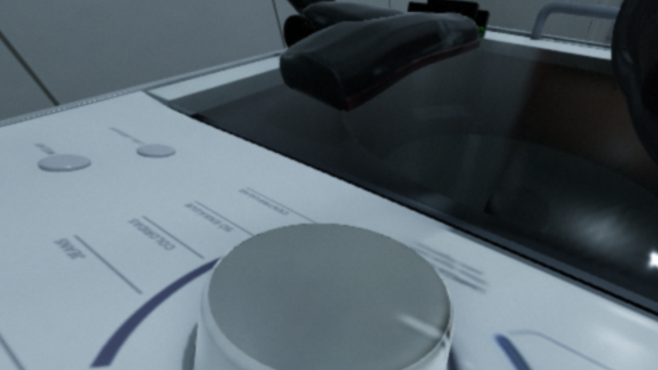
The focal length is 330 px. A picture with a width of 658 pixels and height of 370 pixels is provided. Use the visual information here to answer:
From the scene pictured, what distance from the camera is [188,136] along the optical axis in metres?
0.22

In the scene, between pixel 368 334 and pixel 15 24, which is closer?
pixel 368 334

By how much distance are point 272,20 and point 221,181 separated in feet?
1.55

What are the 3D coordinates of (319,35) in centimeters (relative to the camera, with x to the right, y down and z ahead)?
(-0.1, -11.6, 28.9)

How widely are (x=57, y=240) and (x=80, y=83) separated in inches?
14.88

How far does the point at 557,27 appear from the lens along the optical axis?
2.798 ft

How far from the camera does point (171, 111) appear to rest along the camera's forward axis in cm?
26.3

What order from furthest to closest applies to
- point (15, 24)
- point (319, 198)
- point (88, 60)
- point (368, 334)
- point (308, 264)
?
1. point (88, 60)
2. point (15, 24)
3. point (319, 198)
4. point (308, 264)
5. point (368, 334)

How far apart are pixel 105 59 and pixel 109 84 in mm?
26

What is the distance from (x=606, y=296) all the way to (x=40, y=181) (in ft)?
0.71

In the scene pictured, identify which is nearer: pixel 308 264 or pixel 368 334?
pixel 368 334

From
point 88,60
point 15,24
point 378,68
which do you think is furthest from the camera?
point 88,60

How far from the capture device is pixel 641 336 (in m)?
0.08

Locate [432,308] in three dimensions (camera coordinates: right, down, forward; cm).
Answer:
(2.3, 2.7, 6.7)

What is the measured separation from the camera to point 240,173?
7.09 inches

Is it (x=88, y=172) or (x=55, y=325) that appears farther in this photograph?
(x=88, y=172)

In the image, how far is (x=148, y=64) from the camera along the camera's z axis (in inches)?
18.59

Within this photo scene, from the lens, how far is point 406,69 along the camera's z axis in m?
0.29

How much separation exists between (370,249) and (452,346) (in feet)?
0.12

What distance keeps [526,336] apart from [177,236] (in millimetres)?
118

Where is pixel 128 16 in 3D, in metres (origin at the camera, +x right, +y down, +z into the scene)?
(-0.207, -0.178, 0.445)

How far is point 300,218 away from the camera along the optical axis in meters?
0.14

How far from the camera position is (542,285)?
0.10 meters
